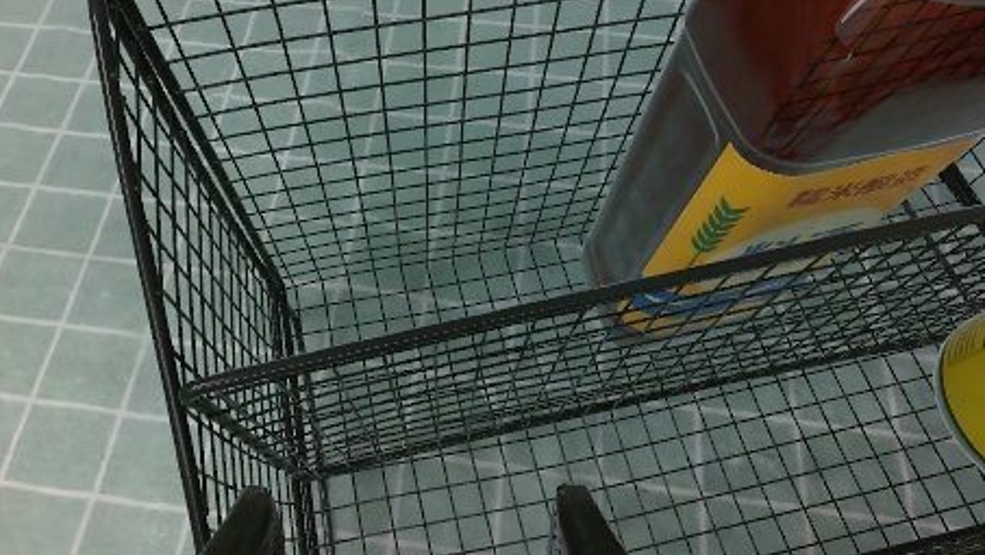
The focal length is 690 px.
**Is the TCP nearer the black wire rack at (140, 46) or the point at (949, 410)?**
The black wire rack — that one's closer.

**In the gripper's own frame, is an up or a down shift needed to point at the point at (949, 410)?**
Go down.

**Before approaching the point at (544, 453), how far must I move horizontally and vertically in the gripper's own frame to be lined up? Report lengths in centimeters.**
Shift 5.8 centimeters right and 13.3 centimeters down.

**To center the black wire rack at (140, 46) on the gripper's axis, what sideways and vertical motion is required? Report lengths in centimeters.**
Shift 7.1 centimeters left and 7.2 centimeters up.

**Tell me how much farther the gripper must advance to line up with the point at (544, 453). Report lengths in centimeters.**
Something like 16.9 centimeters.

